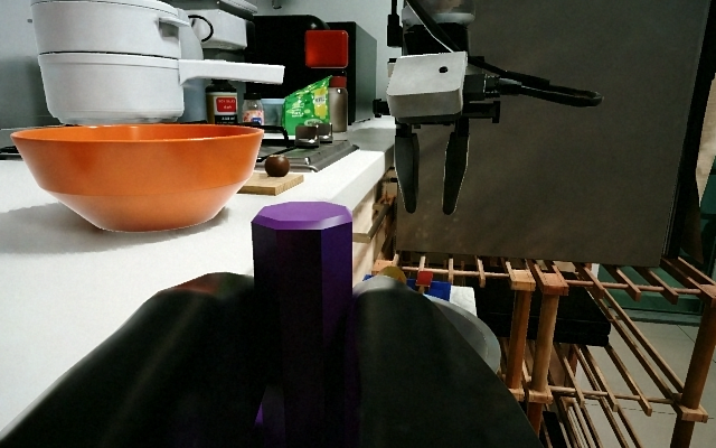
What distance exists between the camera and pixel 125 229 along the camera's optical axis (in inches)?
11.71

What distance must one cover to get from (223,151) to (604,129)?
61.0 cm

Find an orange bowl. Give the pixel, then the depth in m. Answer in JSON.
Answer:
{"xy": [215, 157], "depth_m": 0.283}

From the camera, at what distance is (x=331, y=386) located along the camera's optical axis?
73 mm

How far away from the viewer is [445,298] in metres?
0.393

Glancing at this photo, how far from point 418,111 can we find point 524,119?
1.571 ft

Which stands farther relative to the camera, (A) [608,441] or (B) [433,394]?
(A) [608,441]

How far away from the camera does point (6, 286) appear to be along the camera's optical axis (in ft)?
0.710

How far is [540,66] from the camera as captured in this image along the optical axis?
683 mm

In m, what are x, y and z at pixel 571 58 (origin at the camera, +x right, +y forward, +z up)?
(0.307, 0.674, 0.238)

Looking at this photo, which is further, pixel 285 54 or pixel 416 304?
pixel 285 54

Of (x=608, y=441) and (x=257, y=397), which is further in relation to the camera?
(x=608, y=441)

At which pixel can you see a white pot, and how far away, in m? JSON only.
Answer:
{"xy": [94, 50], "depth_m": 0.624}

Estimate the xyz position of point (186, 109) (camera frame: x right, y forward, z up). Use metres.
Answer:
(-0.325, 0.885, 0.217)

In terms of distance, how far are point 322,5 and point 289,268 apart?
1.929 metres

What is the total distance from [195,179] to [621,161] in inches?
25.51

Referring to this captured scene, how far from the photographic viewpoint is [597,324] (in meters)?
0.859

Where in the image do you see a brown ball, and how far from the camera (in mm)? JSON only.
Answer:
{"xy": [275, 169], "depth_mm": 458}

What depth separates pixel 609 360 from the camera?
1.718 metres

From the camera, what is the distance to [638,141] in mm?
687
